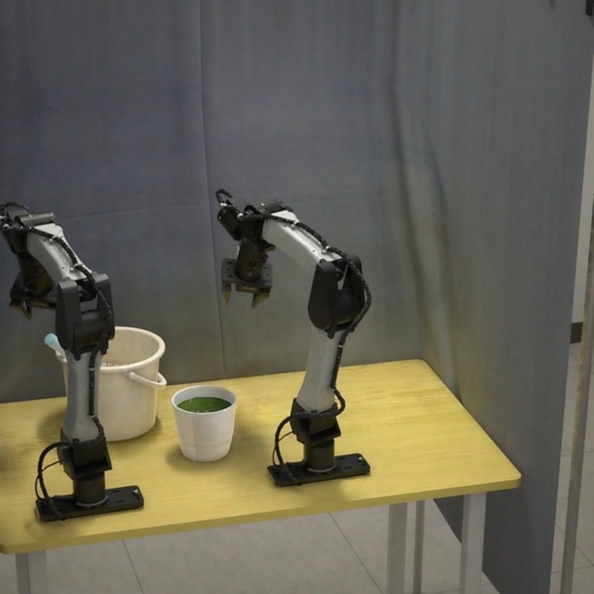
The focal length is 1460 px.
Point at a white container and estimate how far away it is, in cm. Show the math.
Position in the image: (210, 436)
Endpoints: (204, 385), (204, 461)
Size in pixels = 461 - 385 = 76 px
True size ~ 16.3 cm
Distance from the camera = focal length * true size / size in pixels = 1460 * 16.3 / 76 = 313.1 cm
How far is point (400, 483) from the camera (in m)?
2.878
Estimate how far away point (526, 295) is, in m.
2.825
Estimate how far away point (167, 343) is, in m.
3.267
